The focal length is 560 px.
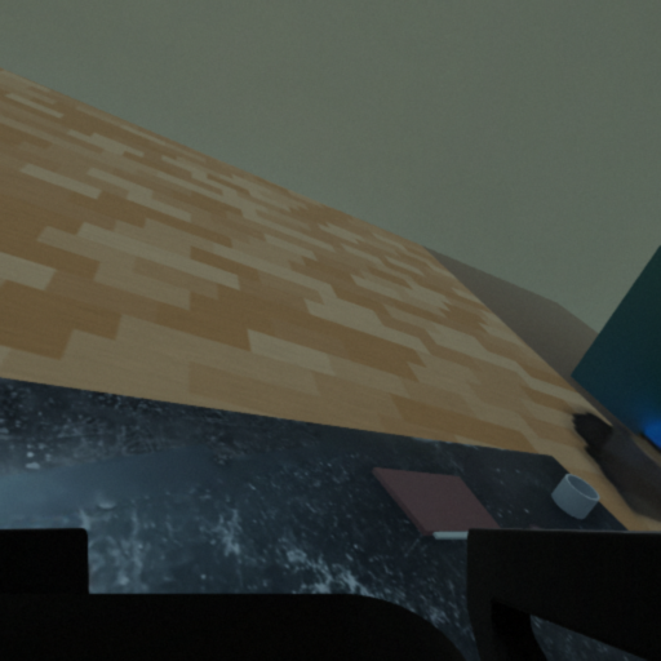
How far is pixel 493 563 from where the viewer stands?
0.267 ft

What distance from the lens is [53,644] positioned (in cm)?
2.0

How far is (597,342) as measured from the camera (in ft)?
5.468

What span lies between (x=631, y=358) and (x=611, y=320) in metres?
0.145

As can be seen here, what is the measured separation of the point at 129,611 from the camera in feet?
0.070

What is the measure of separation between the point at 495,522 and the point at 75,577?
0.313 meters

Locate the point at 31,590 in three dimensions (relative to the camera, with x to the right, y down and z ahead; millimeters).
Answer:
(-42, 37, 79)

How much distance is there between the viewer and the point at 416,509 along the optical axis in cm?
33.1

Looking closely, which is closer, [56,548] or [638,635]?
[638,635]

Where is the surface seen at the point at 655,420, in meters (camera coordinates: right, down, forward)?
(0.826, 0.228, 1.428)

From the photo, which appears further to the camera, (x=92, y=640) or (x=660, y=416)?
(x=660, y=416)

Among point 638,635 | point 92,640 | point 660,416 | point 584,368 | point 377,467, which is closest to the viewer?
point 92,640

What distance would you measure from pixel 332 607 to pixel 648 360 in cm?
170.3

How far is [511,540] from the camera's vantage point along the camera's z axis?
0.074 metres

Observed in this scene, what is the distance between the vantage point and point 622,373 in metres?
1.555

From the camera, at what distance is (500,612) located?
0.083m

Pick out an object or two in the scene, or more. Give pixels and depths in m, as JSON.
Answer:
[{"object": "reddish-brown rectangular plate", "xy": [448, 505], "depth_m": 0.350}]
